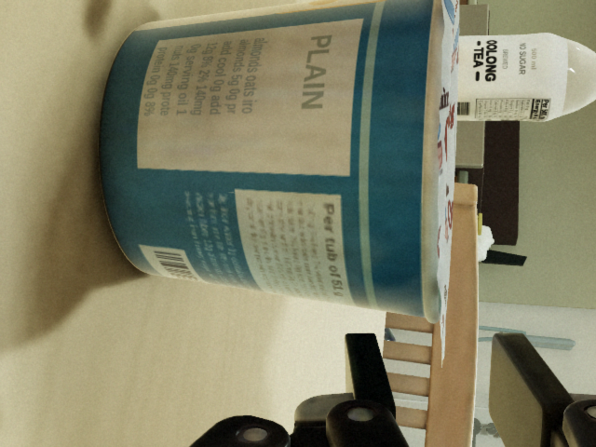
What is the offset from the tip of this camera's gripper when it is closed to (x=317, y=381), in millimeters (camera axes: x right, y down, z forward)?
(-20, 64, 268)

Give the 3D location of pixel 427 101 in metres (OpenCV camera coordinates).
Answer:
(0.026, -0.025, 0.140)

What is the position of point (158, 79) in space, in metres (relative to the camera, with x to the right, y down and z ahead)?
(-0.033, -0.034, 0.163)

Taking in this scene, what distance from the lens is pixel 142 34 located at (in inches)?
6.90

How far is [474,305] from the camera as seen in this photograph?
1.00 meters

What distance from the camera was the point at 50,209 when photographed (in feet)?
0.49

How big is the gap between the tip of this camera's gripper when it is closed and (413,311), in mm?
15

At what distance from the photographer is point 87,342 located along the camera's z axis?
0.542 feet

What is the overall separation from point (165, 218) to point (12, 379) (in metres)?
0.05

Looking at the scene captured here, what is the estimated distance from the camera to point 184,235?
0.17m

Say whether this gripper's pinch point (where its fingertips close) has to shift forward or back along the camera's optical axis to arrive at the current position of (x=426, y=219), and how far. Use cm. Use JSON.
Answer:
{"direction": "back", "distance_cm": 2.3}

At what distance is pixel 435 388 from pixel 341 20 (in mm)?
870

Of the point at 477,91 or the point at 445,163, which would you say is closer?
the point at 445,163

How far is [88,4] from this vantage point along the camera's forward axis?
0.16 metres

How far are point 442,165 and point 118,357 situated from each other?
3.94 inches

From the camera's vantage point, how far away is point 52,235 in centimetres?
15.0

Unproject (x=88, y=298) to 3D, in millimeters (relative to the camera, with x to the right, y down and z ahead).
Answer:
(-50, 18, 165)

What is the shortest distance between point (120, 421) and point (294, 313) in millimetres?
190

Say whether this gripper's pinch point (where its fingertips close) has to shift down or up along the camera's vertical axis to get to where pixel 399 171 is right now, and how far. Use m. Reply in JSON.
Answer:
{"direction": "up", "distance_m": 0.046}

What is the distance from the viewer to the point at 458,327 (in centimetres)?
99.4

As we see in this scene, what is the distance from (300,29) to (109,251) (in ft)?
0.24

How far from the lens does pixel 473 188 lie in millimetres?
1034

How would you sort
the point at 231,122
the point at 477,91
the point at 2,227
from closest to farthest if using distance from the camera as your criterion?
the point at 2,227 → the point at 231,122 → the point at 477,91

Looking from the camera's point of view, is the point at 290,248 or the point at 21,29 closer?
the point at 21,29

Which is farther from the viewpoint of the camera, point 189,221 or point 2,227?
point 189,221

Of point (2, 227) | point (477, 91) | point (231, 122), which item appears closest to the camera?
point (2, 227)

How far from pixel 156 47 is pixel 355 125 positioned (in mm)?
57
